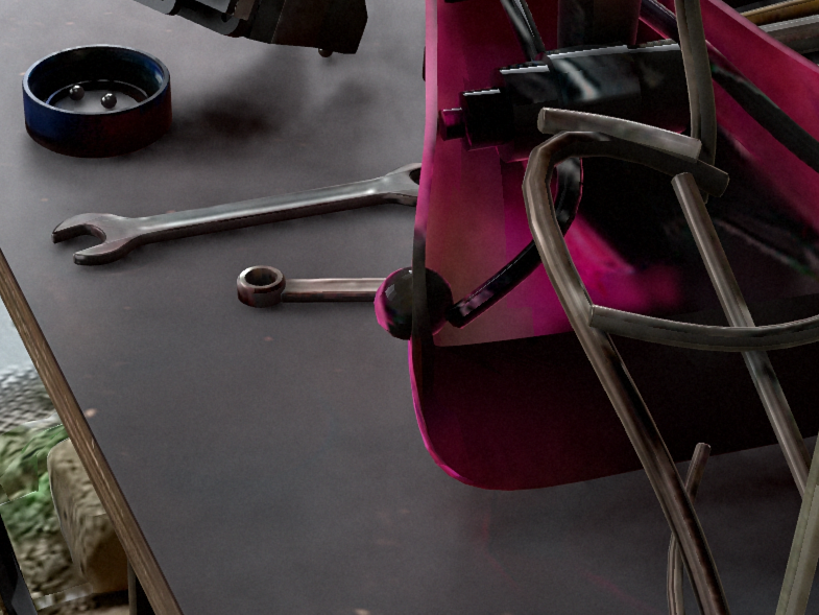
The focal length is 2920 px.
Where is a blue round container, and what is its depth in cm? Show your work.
Pixel: (111, 135)
Opposite edges: (24, 106), (170, 95)
Apparent size = √((170 − 24)² + (106 − 95)²) = 146 px
Real size ≈ 4.2 cm
Depth = focal length × real size / apparent size = 2920 × 4.2 / 146 = 84.0 cm
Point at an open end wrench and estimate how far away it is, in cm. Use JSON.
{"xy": [309, 205], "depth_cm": 82.0}
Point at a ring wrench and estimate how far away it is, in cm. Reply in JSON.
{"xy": [266, 285], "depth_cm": 78.0}
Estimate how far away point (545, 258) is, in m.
0.561
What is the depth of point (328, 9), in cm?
86.6
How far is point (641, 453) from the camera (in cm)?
54.5
